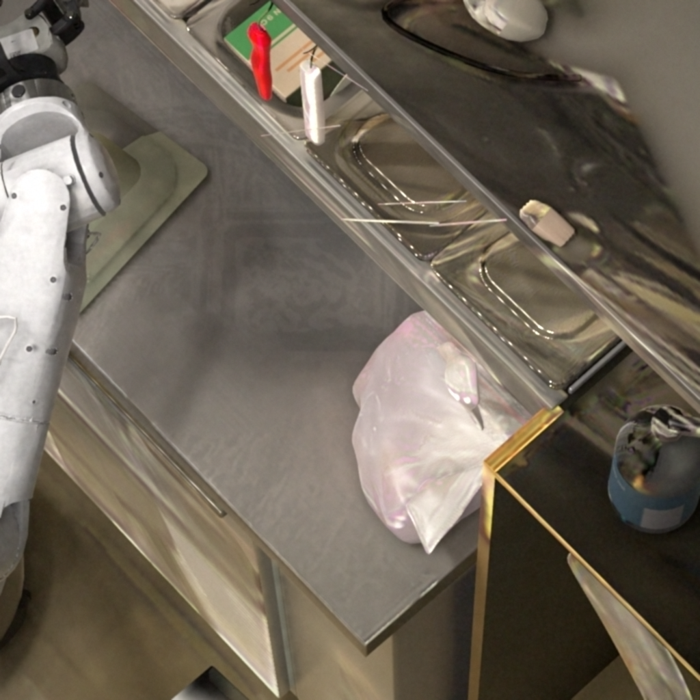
**Question:** Does pixel column 246, row 298 fall at a range of less than 20ft from the camera?
**Answer:** yes

**Question:** Work out whether pixel column 134, row 434 or the red rod at pixel column 261, row 47 is the more distant one.
**Answer:** pixel column 134, row 434

**Question:** Hey, which is nearer the camera, the small pinkish-beige block at pixel column 544, row 219 or pixel column 145, row 324?
**Answer:** small pinkish-beige block at pixel column 544, row 219

**Question:** Which has the larger depth value, the white cylinder at pixel column 310, row 85 or pixel column 286, row 310?
**Answer:** pixel column 286, row 310

**Question:** Is pixel column 245, row 513 at less than 20ft from the camera?
**Answer:** yes

**Question:** camera to pixel column 81, row 292 distance pls
Use feet. No need to be exact. Just the number.
**Answer:** 8

